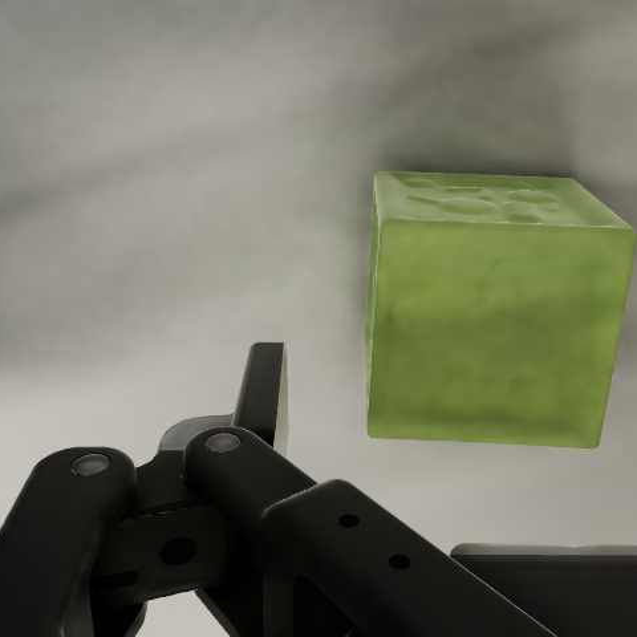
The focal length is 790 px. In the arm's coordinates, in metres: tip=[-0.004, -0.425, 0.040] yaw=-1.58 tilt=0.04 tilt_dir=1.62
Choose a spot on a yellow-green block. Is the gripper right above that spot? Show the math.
Yellow-green block: at (519, 258)
Spot straight below the gripper: (461, 349)
Offset right in the image ≈ 0.011 m
Offset up in the image ≈ 0.022 m
Image right, in the arm's axes = (cos(yaw), sin(yaw)) = (cos(-1.58), sin(-1.58)) = (-0.009, -1.000)
Image up, in the arm's axes = (-sin(yaw), cos(yaw)) = (1.000, -0.009)
Move = offset right × image right + offset up × image up = 0.011 × (-0.009, -1.000) + 0.022 × (1.000, -0.009) = (0.022, -0.011) m
Target = tip + move = (-0.004, -0.425) + (0.022, -0.011) = (0.018, -0.436) m
Distance to move = √(0.022² + (-0.011)²) = 0.025 m
Lined up (within 0.02 m)? 0.025 ≥ 0.02, so no
